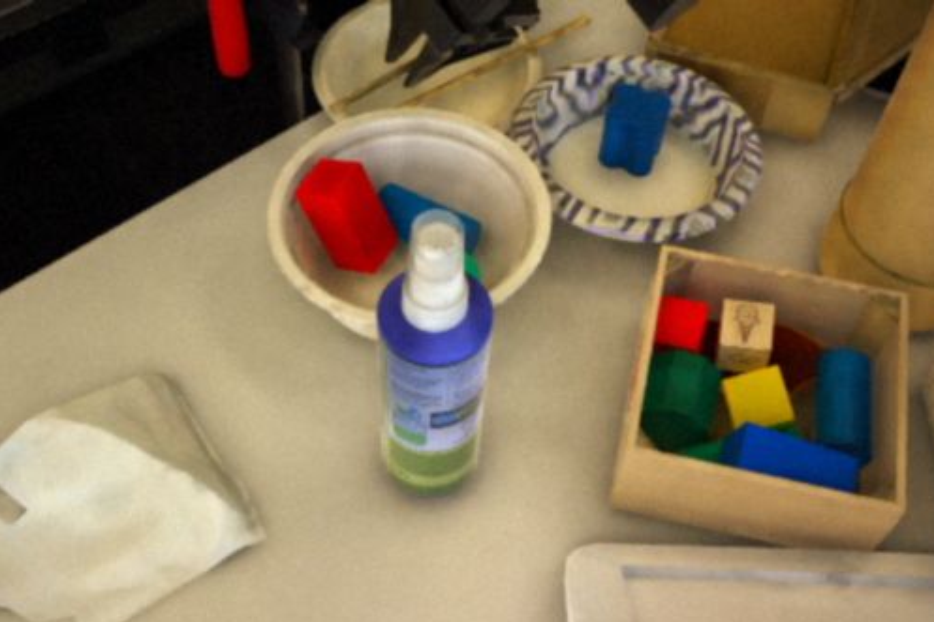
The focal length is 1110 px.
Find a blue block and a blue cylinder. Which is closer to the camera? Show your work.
Blue block: at (641, 132), depth: about 66.7 cm
Blue cylinder: at (837, 382), depth: about 58.4 cm
Comparison: 58.4 < 66.7
Answer: blue cylinder
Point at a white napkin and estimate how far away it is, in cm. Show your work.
Location: (130, 534)
Endpoints: (25, 421), (136, 612)
Span in the image = sqrt((136 - 25)^2 + (612 - 421)^2) = 221 px
Actual span: about 11.1 cm
Distance from the camera = focal length * actual span / span in the image = 1110 * 11.1 / 221 = 55.8 cm
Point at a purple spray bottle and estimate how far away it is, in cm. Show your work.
Location: (446, 436)
Endpoints: (379, 384), (484, 384)
Span in the image = 484 - 379 = 105 px
Actual span: about 4.7 cm
Distance from the camera = focal length * actual span / span in the image = 1110 * 4.7 / 105 = 49.7 cm
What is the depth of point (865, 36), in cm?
70.0
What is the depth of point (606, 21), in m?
0.783
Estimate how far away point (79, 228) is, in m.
1.620
